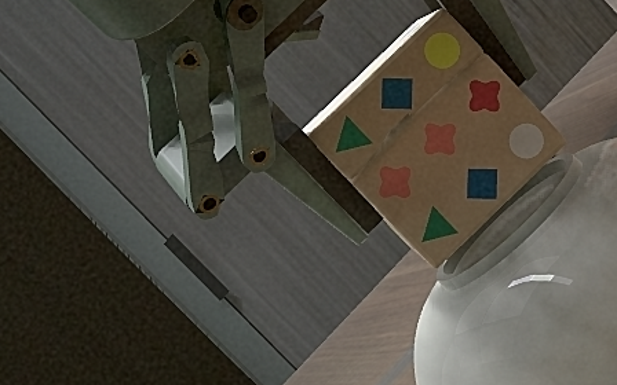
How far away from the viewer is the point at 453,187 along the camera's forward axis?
39.2 centimetres

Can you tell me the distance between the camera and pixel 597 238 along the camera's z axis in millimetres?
368

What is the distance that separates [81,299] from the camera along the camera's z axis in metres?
2.030

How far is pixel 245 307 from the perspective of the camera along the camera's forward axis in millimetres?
2147

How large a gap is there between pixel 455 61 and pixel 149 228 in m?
1.751

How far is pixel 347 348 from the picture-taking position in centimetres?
79.5

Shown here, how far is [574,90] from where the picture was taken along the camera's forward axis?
90.0cm

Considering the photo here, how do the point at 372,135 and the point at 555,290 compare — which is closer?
the point at 555,290

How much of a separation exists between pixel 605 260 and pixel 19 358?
1724mm

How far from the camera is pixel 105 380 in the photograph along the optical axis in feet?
6.611

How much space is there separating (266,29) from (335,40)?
1912 millimetres

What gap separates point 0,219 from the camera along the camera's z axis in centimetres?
201.7

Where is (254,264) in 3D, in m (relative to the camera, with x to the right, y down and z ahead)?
(-0.087, 0.118, 2.162)

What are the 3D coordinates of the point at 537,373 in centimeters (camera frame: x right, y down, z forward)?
(6.4, 5.1, 36.5)

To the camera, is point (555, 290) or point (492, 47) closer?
point (555, 290)

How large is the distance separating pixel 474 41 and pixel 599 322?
93mm
